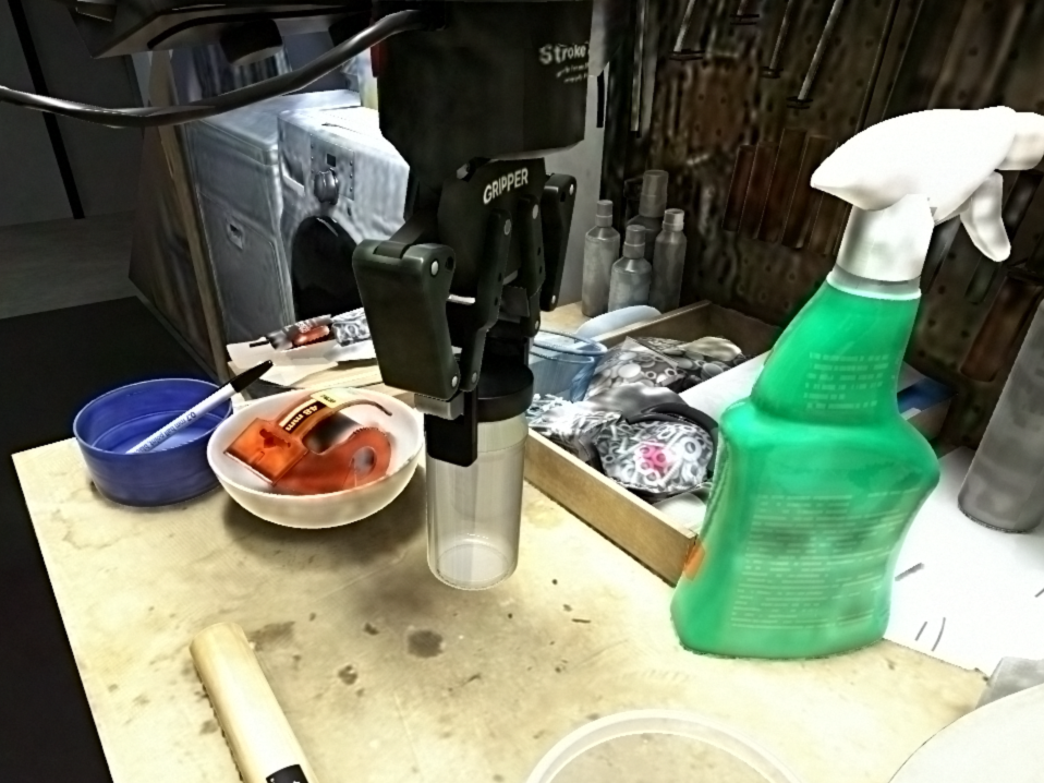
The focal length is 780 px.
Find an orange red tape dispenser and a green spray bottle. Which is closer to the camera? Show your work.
Orange red tape dispenser: pixel (294, 446), depth: about 48.9 cm
Green spray bottle: pixel (854, 482), depth: about 35.8 cm
Depths: 35.8 < 48.9
Answer: green spray bottle
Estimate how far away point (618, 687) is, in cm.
40.7
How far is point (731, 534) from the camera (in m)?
0.381
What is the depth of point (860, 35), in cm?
56.3
